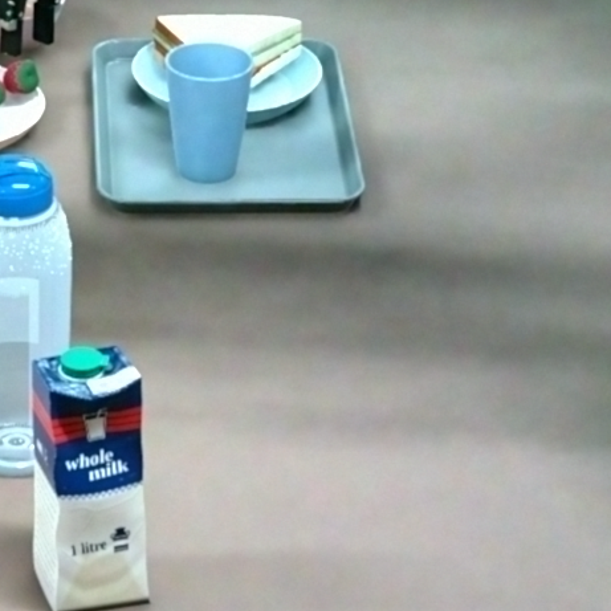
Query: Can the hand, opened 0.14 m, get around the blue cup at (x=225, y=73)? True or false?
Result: True.
